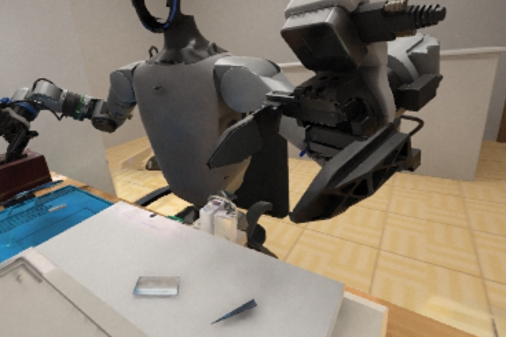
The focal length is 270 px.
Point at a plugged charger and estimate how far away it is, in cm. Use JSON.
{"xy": [211, 220], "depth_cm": 41.1}
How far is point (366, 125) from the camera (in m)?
0.170
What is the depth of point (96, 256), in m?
0.267
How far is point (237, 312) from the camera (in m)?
0.187
